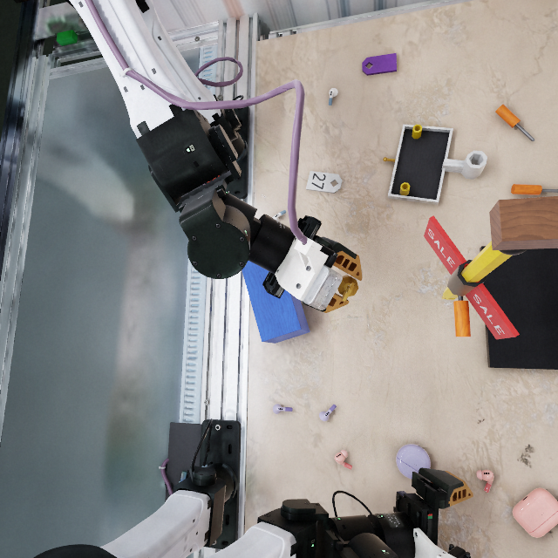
camera depth of the red sale sign near (488, 315): 410 millimeters
the purple tag near (381, 65) vs the pink charging case near (531, 512) nearer: The pink charging case
the white-framed black tray near (415, 185) z-depth: 693 millimeters
deeper object, point (222, 36) vs point (167, 49): Point (222, 36)
distance camera to point (377, 12): 828 millimeters
viewer distance to point (524, 316): 604 millimeters
viewer distance to point (344, 202): 724 millimeters
depth of point (503, 260): 302 millimeters
